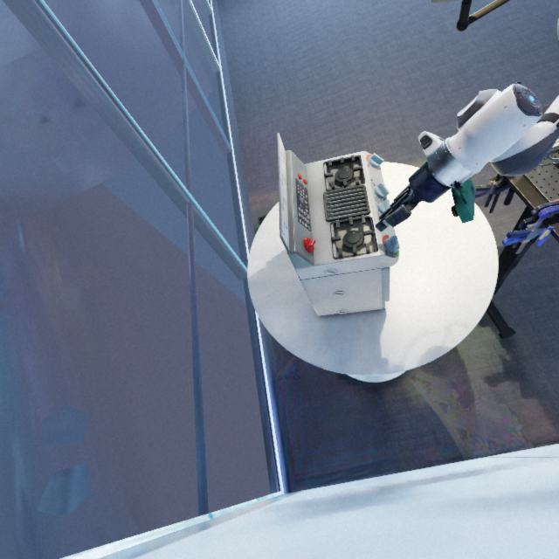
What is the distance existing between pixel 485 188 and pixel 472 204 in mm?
753

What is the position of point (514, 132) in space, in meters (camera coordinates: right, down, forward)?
(0.394, -0.247, 0.574)

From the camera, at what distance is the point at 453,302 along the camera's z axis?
1122mm

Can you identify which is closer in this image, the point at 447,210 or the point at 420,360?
the point at 420,360

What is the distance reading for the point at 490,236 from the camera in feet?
3.894

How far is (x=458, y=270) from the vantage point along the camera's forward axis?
1164mm

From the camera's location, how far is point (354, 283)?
0.997 meters

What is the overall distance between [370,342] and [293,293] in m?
0.334

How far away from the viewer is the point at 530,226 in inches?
45.89

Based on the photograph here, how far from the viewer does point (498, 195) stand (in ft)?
4.350

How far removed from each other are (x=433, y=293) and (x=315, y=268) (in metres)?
0.490

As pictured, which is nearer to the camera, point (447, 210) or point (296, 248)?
point (296, 248)

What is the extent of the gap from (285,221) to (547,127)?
55.1 centimetres

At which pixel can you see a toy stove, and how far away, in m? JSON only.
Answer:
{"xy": [330, 195], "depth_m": 0.985}

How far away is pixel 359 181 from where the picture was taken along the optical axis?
1.016m

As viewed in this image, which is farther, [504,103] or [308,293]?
[308,293]

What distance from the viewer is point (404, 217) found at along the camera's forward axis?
0.720 m

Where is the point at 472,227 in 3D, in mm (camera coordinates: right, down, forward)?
(690, -185, 1218)
